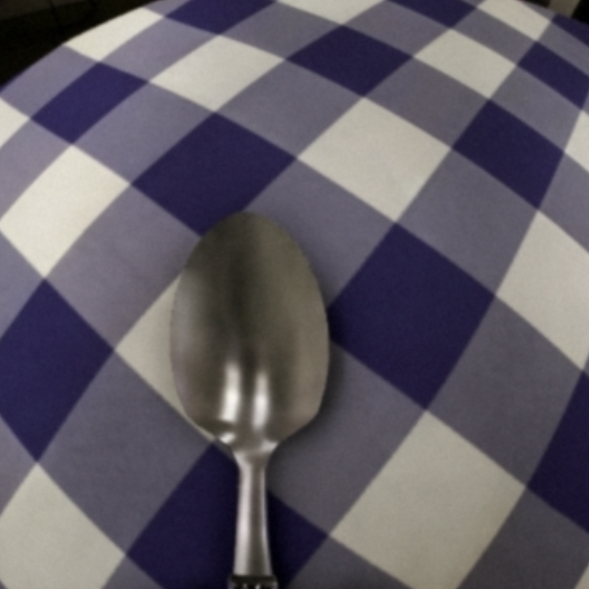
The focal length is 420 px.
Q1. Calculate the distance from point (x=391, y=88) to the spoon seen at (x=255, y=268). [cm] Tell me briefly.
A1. About 10.7 cm.

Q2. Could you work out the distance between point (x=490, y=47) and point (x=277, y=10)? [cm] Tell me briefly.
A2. Estimated: 11.1 cm.

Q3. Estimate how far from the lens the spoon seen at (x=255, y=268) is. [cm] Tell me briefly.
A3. Roughly 10.9 cm.

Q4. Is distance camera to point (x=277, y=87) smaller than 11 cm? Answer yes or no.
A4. No

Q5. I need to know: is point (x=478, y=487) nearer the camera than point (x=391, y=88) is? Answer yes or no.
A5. Yes

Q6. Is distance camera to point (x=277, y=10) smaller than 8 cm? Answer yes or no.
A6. No

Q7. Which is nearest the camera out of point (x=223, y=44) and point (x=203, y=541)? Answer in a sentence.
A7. Point (x=203, y=541) is in front.

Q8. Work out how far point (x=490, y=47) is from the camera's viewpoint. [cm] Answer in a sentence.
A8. That's 17.8 cm.

